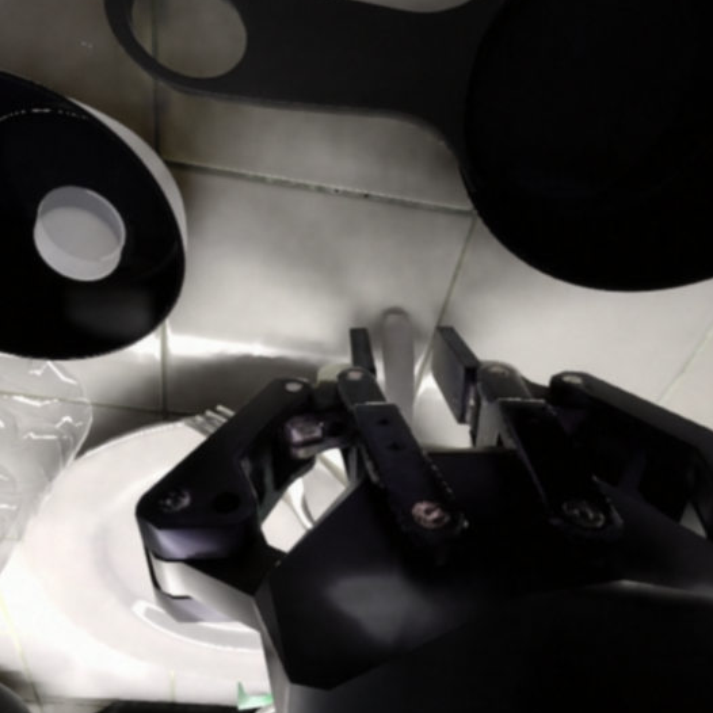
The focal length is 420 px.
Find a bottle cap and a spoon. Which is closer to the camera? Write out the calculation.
Bottle cap: pixel (82, 224), depth: about 14.4 cm
Spoon: pixel (393, 347), depth: about 16.7 cm
Compare the depths: 14.4 < 16.7
Closer to the camera: bottle cap
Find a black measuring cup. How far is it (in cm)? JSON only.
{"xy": [582, 144], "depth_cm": 12.4}
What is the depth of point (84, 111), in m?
0.099
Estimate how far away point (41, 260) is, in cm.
15.9
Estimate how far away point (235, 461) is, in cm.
9.3
